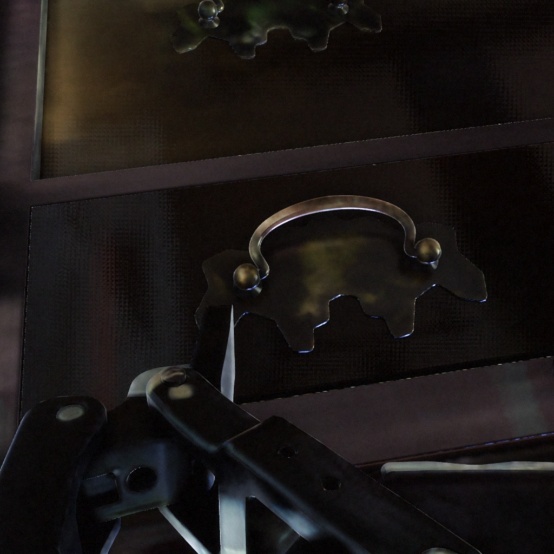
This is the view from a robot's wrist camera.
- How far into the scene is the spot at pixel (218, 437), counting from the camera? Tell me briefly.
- Estimated at 10 centimeters.
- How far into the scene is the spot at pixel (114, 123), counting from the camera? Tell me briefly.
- Estimated at 25 centimeters.
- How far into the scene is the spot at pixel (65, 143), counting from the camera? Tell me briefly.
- Estimated at 25 centimeters.
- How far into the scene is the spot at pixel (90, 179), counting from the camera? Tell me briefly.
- Estimated at 23 centimeters.
